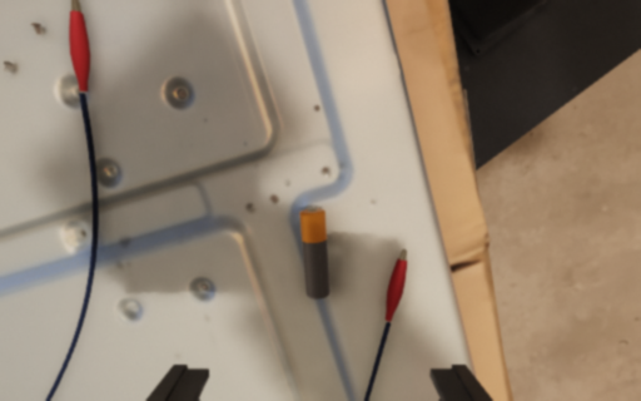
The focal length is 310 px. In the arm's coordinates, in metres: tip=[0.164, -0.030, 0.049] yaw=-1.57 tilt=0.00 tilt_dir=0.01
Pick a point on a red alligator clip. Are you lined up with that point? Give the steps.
Red alligator clip: at (76, 31)
Going straight down, the gripper lands at: (319, 298)
Offset right in the image ≈ -0.121 m
Offset up in the image ≈ 0.139 m
Image right, in the arm's axes = (cos(yaw), sin(yaw)) = (cos(-1.57), sin(-1.57)) = (0.001, -1.000)
Image up, in the arm's axes = (-sin(yaw), cos(yaw)) = (1.000, 0.001)
Move = offset right · image right + offset up · image up = -0.121 · (0.001, -1.000) + 0.139 · (1.000, 0.001) = (0.139, 0.121) m
Target = tip + move = (0.164, -0.030) + (0.139, 0.121) = (0.303, 0.091) m
Distance to move = √(0.139² + 0.121²) = 0.184 m
Lined up (within 0.02 m)? 0.184 ≥ 0.02, so no
